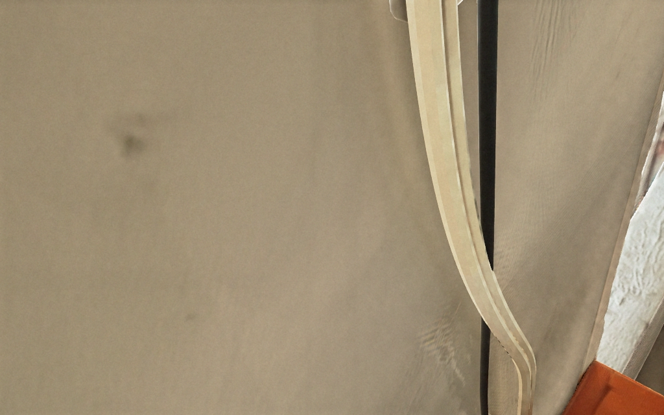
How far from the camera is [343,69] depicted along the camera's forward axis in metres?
0.101

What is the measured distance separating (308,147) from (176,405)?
45 mm

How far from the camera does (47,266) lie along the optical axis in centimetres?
7.2

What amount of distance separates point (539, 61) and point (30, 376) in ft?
0.455

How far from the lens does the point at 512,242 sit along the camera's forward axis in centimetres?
21.6

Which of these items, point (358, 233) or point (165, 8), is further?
point (358, 233)

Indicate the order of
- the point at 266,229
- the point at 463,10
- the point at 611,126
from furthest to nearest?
the point at 611,126
the point at 463,10
the point at 266,229

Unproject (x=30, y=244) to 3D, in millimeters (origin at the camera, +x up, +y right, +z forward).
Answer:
(-4, -32, 69)

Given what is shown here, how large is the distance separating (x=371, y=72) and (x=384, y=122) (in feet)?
0.041

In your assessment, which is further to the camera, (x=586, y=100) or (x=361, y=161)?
(x=586, y=100)

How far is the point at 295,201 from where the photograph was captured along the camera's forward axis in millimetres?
105

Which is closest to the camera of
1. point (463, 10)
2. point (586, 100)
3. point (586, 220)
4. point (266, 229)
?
point (266, 229)

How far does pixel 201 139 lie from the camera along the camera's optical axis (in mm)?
83

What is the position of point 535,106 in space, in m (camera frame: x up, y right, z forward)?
(0.028, 0.056, 0.179)

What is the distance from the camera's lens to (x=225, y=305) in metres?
0.102

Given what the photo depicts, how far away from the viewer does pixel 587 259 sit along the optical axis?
34.1cm

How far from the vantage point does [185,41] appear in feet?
0.245

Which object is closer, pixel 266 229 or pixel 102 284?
pixel 102 284

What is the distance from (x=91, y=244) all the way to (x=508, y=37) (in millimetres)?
106

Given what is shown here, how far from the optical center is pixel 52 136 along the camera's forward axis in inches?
2.60

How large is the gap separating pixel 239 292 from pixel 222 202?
19mm

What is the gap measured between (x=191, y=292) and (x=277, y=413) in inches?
1.90

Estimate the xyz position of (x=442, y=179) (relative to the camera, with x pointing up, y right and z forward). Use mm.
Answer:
(5, 21, 123)
